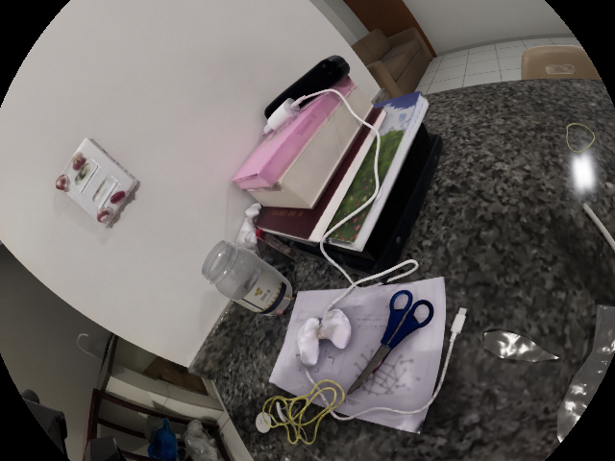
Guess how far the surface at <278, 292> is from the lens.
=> 327 mm.
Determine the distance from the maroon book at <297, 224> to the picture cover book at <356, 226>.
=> 79 mm.
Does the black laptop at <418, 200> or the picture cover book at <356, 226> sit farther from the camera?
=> The black laptop.
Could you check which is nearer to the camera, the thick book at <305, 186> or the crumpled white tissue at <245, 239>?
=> The thick book.
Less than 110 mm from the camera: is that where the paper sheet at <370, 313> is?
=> No.
